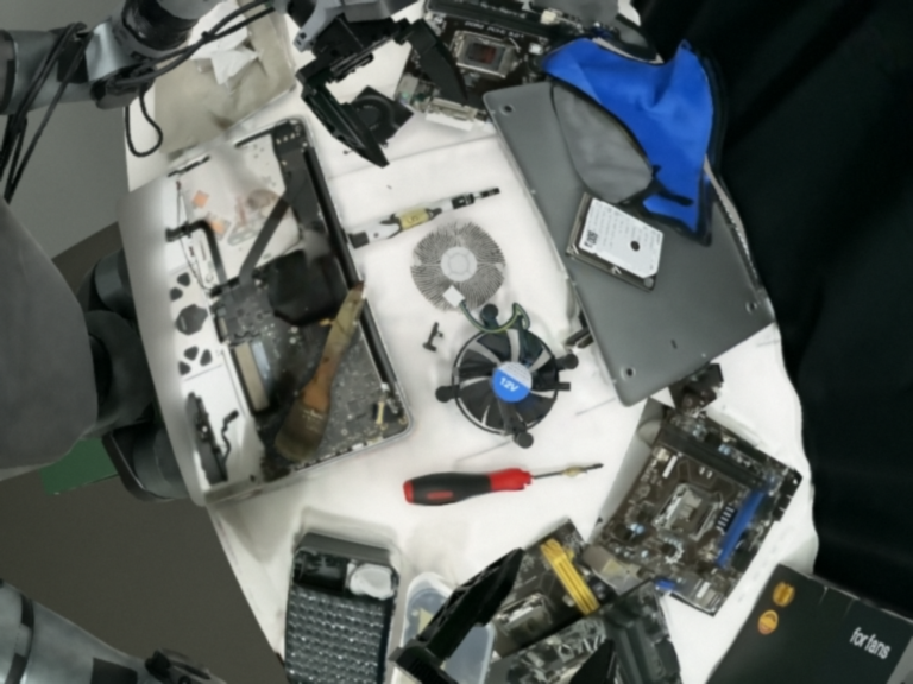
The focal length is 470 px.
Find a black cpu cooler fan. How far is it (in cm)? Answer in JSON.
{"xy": [505, 403], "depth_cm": 39.5}
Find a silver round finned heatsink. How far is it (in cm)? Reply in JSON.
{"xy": [480, 257], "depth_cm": 43.4}
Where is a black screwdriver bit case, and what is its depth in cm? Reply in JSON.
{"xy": [361, 578], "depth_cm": 36.8}
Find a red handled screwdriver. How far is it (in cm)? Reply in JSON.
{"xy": [461, 489], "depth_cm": 40.0}
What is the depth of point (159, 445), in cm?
44.1
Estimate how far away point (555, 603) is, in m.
0.421
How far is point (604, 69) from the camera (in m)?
0.443
